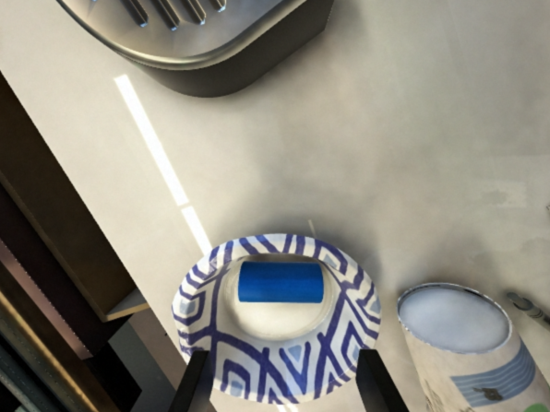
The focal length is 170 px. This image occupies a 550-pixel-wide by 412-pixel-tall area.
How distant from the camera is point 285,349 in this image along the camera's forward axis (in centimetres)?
16.6

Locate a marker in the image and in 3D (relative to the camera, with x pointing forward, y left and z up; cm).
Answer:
(536, 312), at (14.8, -22.9, -9.3)

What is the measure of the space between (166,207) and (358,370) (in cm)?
15.9

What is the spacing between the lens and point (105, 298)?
10.48 inches

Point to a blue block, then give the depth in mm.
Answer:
(287, 277), 125 mm

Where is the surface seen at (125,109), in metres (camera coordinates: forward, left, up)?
(0.123, 0.105, 0.069)

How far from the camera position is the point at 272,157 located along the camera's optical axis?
130 mm

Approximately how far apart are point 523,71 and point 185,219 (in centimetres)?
26.9

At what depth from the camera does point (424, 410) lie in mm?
197

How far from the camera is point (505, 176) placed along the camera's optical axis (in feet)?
0.43

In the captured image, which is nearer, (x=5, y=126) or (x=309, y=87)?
(x=309, y=87)

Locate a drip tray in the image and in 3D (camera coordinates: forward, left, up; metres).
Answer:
[256, 62], at (0.097, 0.011, 0.083)

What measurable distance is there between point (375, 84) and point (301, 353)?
228mm

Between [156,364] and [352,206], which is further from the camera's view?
[156,364]

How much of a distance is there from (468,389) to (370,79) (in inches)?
8.12

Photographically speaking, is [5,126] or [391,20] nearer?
[391,20]

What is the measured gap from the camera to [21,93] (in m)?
0.12

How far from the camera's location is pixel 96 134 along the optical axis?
128 millimetres

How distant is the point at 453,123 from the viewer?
0.402 feet

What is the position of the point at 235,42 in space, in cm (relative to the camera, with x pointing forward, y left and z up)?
(7.8, 1.8, 7.5)
